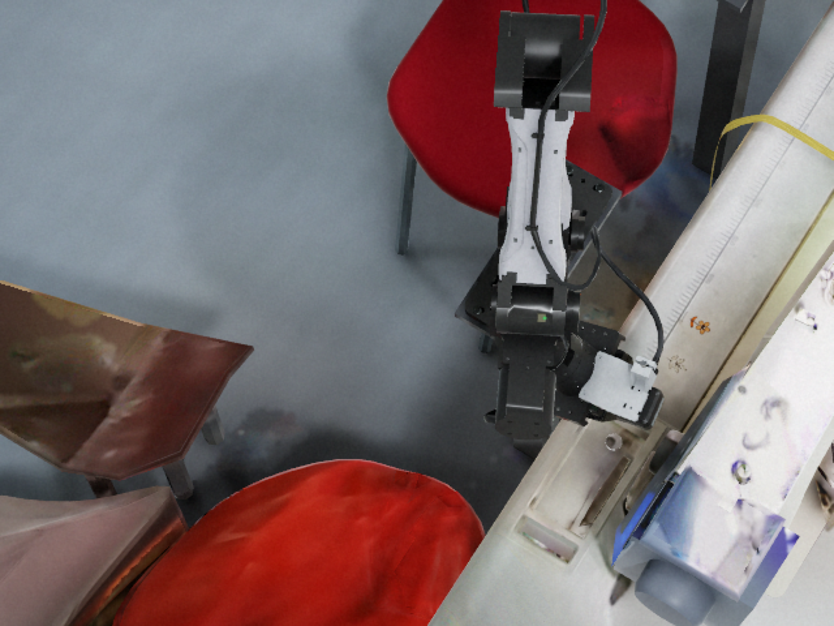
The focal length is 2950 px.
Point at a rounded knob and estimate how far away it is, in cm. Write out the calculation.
Pixel: (662, 591)
Opposite edges: (640, 573), (707, 615)
Size in pixels = √((707 - 640)² + (615 - 573)²) = 79 px
Physical size ≈ 7.5 cm
Distance = focal length × physical size / size in pixels = 2950 × 7.5 / 79 = 280.1 cm
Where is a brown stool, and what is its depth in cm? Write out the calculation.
Pixel: (133, 401)
Opposite edges: (84, 476), (126, 318)
Size in pixels = √((126 - 84)² + (476 - 318)²) = 163 px
Physical size ≈ 20.0 cm
Distance = focal length × physical size / size in pixels = 2950 × 20.0 / 163 = 362.0 cm
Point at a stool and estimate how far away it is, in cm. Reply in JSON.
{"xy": [404, 214], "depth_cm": 380.2}
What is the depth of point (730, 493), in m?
2.82
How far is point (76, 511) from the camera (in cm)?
353.3
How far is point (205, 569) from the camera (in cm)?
352.5
